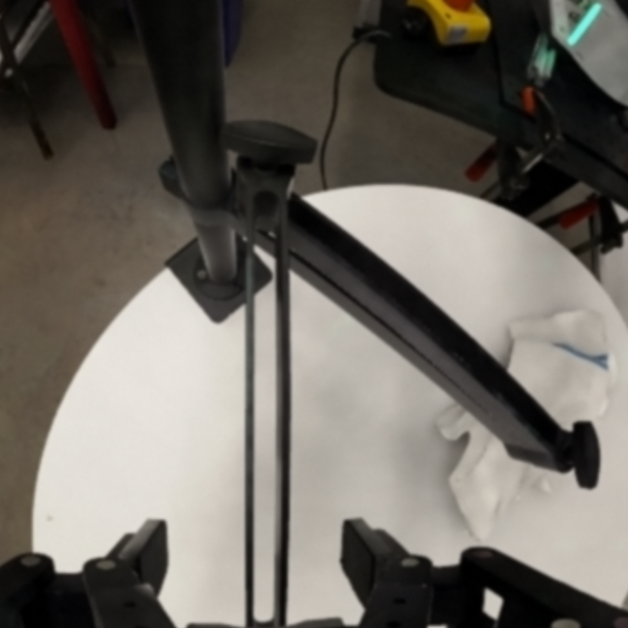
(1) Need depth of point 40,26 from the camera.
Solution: 762 millimeters
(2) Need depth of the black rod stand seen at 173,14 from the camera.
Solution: 85 millimeters
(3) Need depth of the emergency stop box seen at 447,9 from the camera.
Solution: 358 millimeters
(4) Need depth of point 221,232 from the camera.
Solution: 257 millimeters
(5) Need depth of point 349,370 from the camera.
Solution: 404 millimeters
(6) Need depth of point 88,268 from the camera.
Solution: 1043 millimeters
